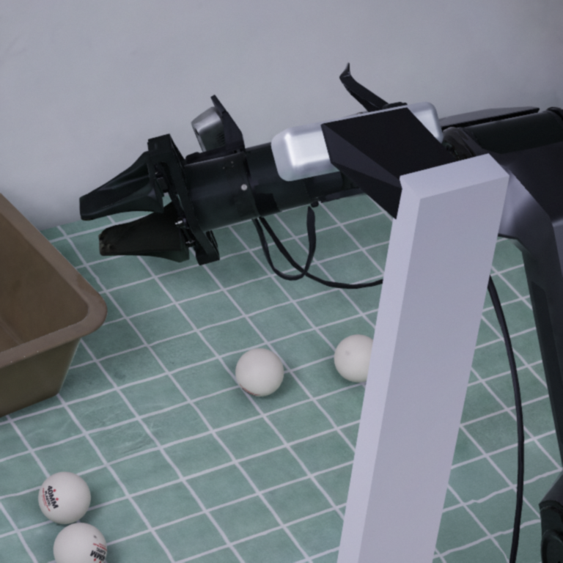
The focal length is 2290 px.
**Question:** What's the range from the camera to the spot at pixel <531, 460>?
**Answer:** 1.87 meters

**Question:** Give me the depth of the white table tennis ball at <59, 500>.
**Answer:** 1.74 meters

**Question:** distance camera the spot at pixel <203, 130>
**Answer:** 1.91 meters

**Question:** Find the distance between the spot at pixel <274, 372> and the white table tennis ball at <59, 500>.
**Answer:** 0.23 meters

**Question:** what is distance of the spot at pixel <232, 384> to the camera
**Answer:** 1.91 meters

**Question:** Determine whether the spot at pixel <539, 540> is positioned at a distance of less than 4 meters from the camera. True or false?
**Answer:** true

